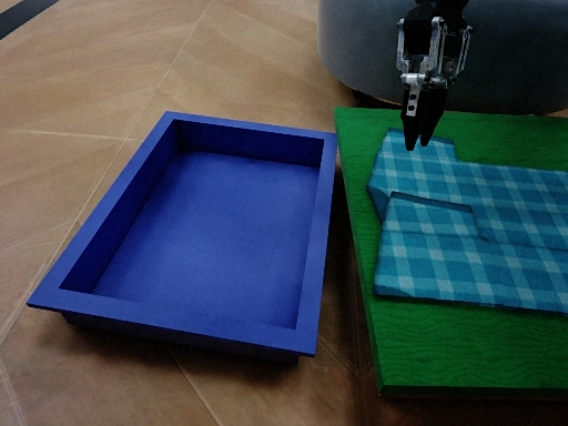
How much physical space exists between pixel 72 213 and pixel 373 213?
432 millimetres

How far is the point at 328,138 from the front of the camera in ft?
2.033

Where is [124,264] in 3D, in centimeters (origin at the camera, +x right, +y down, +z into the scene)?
(-20.8, 6.8, 49.9)

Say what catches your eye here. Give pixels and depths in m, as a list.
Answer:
- tub (214,233): 0.544 m
- board (435,333): 0.359 m

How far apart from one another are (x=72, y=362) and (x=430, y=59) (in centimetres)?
47.1

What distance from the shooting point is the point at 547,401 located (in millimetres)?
409

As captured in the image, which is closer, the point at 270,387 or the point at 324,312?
the point at 270,387

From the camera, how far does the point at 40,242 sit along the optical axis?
0.524 m

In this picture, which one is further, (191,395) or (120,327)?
(120,327)

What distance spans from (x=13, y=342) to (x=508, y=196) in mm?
617

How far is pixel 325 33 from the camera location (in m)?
0.744

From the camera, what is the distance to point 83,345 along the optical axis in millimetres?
426

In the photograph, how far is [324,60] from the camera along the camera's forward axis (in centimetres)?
78.0

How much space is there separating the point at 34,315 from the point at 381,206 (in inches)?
16.99

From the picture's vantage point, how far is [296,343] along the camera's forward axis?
14.66 inches

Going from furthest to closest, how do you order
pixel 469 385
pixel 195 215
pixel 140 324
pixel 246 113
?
pixel 246 113
pixel 195 215
pixel 140 324
pixel 469 385

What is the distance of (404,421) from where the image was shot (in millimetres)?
388

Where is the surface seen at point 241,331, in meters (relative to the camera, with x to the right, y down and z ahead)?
(-0.042, 0.117, 0.378)
